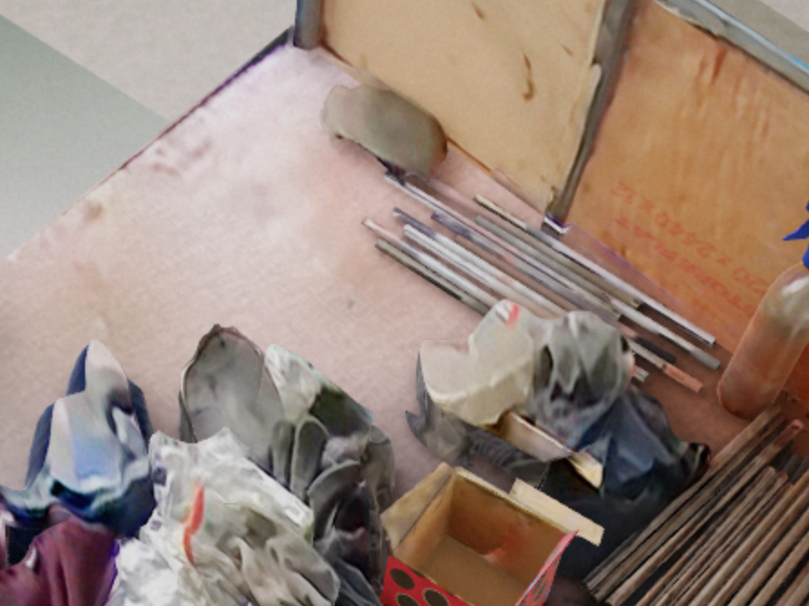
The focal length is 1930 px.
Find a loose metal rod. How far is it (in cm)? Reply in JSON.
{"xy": [712, 364], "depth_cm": 226.2}
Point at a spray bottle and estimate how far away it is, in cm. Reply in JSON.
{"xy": [779, 319], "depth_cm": 210.3}
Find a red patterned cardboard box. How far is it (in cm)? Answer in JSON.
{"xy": [444, 556], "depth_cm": 206.0}
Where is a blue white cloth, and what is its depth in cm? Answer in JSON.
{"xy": [62, 480], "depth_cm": 194.8}
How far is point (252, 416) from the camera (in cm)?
202.5
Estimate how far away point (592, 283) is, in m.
2.33
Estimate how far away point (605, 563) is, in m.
2.05
